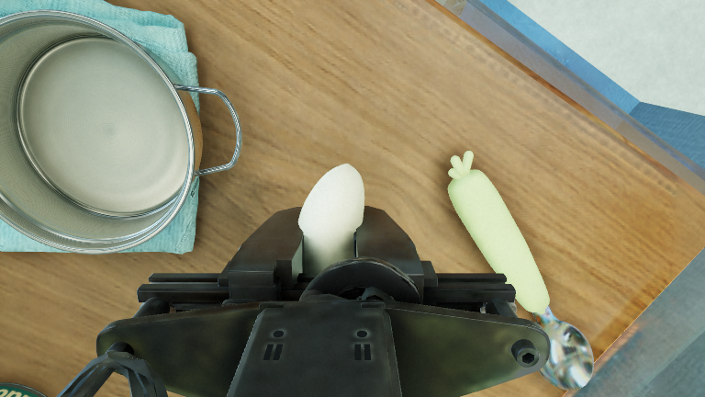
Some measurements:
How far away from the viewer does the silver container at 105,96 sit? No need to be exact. 20 cm
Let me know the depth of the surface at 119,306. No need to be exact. 24 cm
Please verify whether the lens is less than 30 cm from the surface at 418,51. yes
